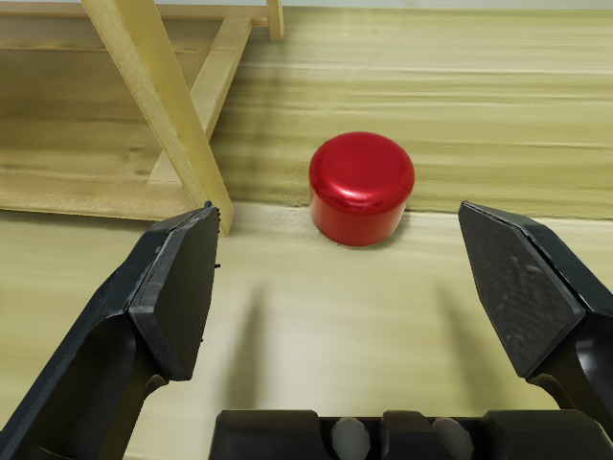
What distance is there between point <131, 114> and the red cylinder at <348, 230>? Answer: 6.4 inches
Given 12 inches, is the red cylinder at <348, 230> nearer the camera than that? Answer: yes
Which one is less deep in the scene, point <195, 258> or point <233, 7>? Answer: point <195, 258>
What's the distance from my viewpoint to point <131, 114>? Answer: 7.9 inches
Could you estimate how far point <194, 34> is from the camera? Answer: 9.9 inches
